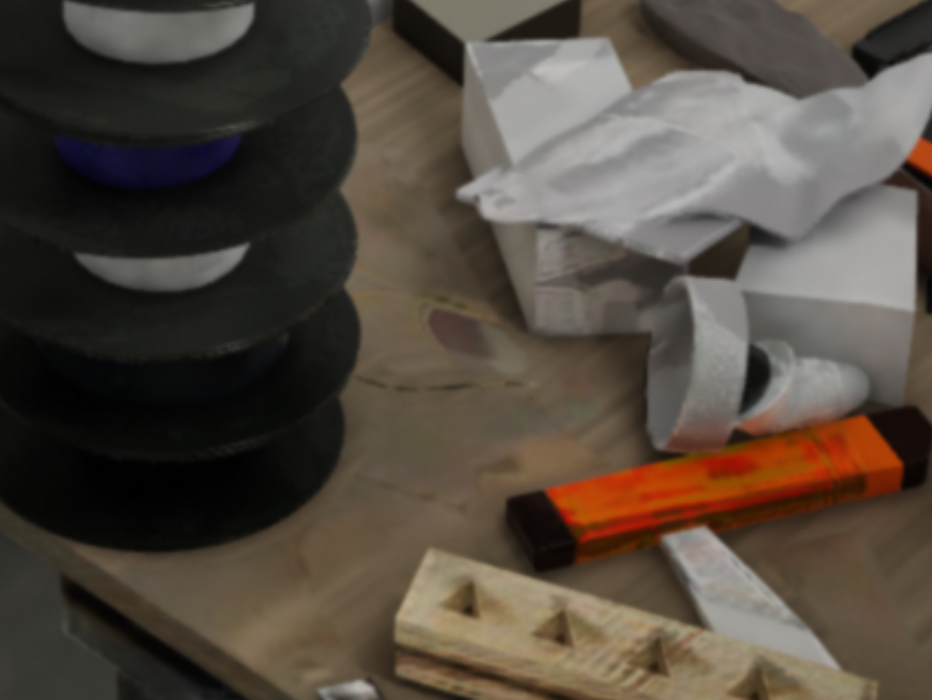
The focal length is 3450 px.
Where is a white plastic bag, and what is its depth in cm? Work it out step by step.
Location: (727, 151)
Edges: (470, 182), (912, 151)
Apparent size = √((912 - 470)² + (182 - 151)²) = 443 px
Real size ≈ 24.7 cm
Distance from the camera = focal length · real size / apparent size = 3450 · 24.7 / 443 = 192.4 cm
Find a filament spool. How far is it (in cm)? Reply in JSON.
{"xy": [100, 78], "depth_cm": 163.2}
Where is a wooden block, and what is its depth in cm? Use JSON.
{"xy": [648, 692], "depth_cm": 161.9}
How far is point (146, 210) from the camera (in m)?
1.662
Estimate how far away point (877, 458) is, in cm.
179.7
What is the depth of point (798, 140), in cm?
192.4
